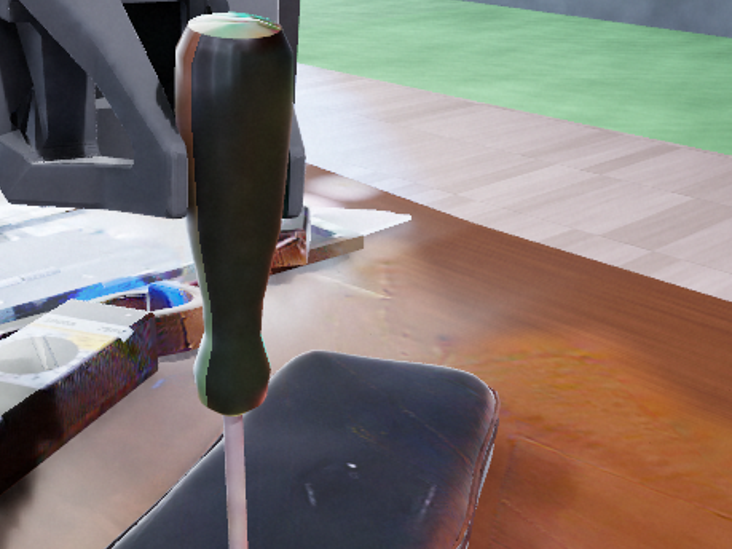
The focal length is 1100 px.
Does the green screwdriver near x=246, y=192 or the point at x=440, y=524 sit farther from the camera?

The point at x=440, y=524, I'd say.

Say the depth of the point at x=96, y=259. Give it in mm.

Somewhere near 800 millimeters.

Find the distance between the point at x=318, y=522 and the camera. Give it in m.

Maybe 0.463 meters.

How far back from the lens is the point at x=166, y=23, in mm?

I'd say 286 millimeters.

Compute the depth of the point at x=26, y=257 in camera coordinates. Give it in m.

Roughly 0.801 meters from the viewpoint.

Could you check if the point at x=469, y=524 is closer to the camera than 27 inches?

yes

